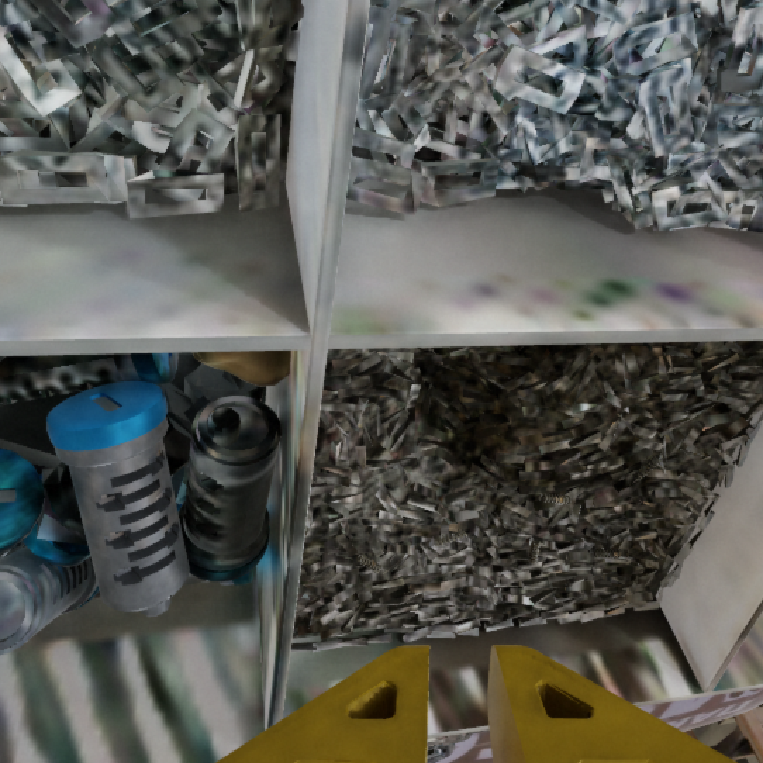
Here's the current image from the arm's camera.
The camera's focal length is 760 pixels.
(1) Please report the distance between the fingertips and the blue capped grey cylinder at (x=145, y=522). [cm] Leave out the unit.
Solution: 4.6
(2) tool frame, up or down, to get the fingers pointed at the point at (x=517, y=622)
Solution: down
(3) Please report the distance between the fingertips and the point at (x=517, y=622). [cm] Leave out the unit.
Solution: 5.8
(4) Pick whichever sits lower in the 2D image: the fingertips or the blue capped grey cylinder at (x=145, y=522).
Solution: the fingertips
